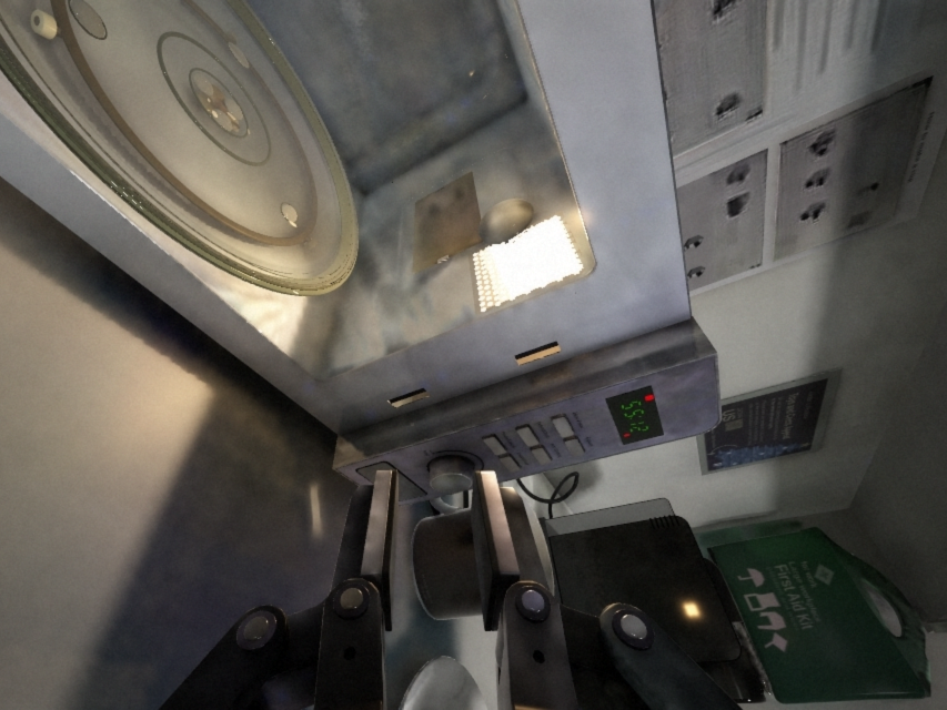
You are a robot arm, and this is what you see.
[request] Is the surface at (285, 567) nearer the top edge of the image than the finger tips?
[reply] No.
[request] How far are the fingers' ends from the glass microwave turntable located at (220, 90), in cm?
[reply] The glass microwave turntable located at (220, 90) is 28.3 cm away.
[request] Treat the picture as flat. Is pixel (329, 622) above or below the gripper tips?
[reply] In the picture, pixel (329, 622) is below the gripper tips.
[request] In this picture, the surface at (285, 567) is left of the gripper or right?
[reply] The answer is left.
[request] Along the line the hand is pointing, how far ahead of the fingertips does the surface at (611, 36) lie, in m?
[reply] Approx. 0.064 m.
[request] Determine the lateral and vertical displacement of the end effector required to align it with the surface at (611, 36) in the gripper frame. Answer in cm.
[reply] The sideways and vertical offset from the gripper's axis to the surface at (611, 36) is 5.7 cm right and 13.4 cm up.
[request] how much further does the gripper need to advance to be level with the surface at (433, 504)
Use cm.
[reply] 19.3 cm along the approach axis.
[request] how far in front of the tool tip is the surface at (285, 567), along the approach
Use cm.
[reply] Estimated 6.4 cm.
